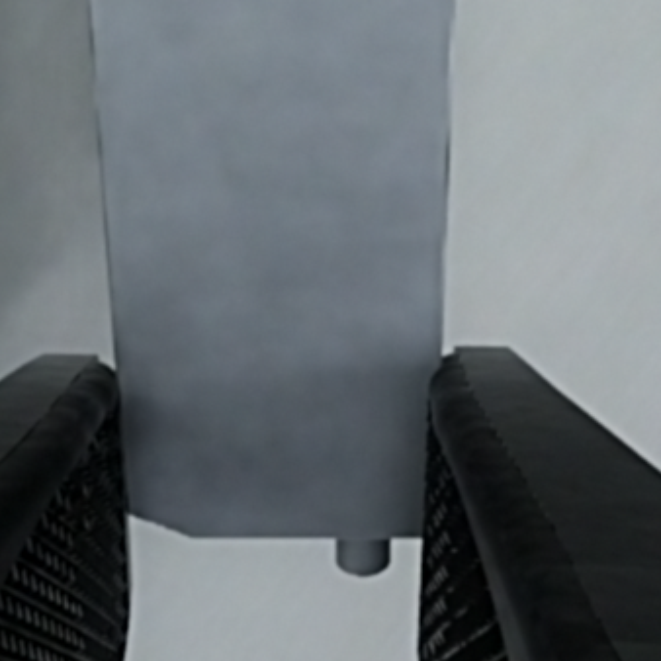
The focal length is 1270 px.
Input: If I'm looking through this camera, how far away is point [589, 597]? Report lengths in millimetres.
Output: 51
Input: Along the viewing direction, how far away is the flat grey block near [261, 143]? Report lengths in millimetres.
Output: 77
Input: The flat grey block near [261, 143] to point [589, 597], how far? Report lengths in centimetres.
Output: 3.7
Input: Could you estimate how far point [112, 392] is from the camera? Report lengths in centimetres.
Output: 8.2
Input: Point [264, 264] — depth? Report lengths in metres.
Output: 0.080
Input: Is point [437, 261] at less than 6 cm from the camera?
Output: No
